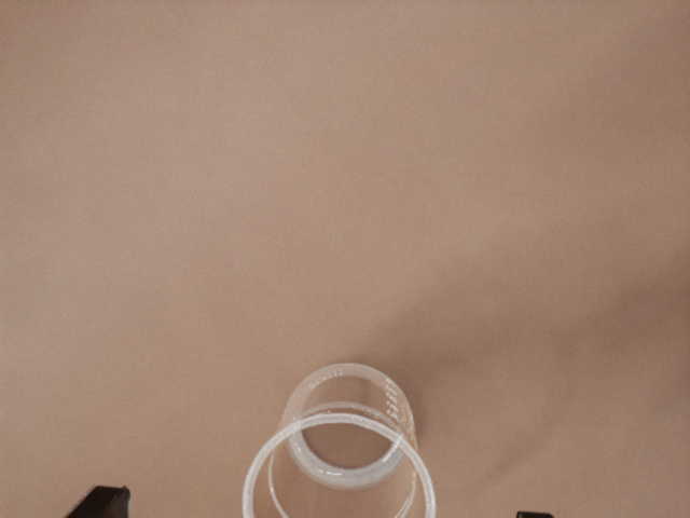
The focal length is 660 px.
### Taking 4 inches as the threshold, is the surface at (610, 476) beyond it from the camera? Yes or no?
yes

### I'm wondering how far the surface at (445, 337) is from the surface at (658, 90). [inches] Roughly is fine. Number only.
4

### At what distance from the camera does the surface at (445, 337) appear (inches)? Roughly is fine. Number only.
9

### Can you measure the surface at (398, 294) to the surface at (610, 476) (inches)? Roughly is fine. Number only.
4

### Range to the surface at (398, 294) (inches)? Roughly is fine. Number only.
9

